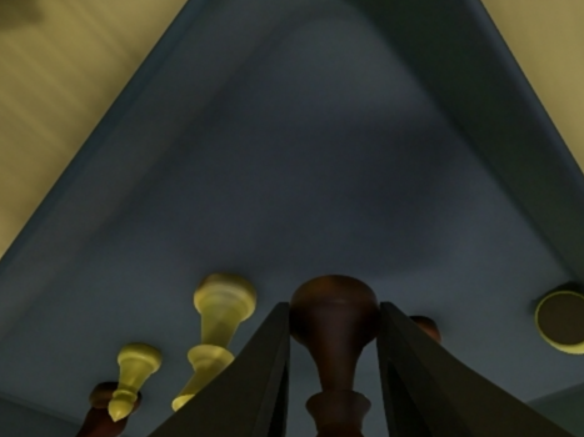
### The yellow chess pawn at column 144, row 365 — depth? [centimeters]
19.1

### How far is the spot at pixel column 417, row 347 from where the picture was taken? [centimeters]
7.0

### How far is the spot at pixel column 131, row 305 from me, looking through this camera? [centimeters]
17.7

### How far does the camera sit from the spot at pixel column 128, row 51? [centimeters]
11.0

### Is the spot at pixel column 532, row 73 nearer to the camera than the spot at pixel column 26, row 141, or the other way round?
spot at pixel column 532, row 73

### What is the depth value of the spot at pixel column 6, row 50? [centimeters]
11.2

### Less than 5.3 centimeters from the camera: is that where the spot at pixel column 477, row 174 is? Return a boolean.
False

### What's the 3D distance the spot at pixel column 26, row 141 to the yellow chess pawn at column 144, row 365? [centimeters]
11.8

